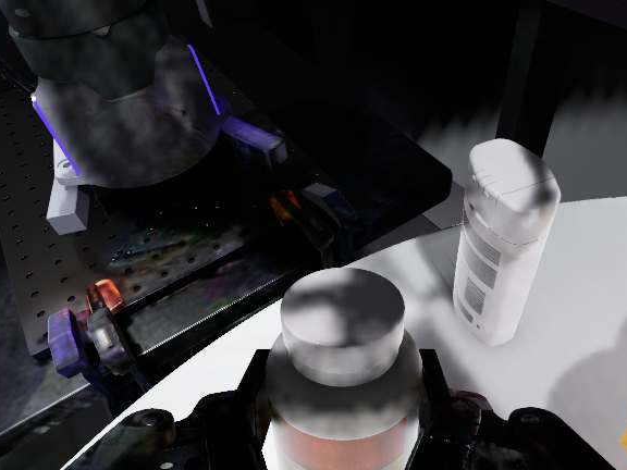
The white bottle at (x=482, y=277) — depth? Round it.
Maybe 23 centimetres.
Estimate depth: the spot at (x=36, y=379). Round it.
The spot at (x=36, y=379) sits about 40 centimetres away.
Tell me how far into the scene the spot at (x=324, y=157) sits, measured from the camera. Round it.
I'd estimate 54 centimetres.
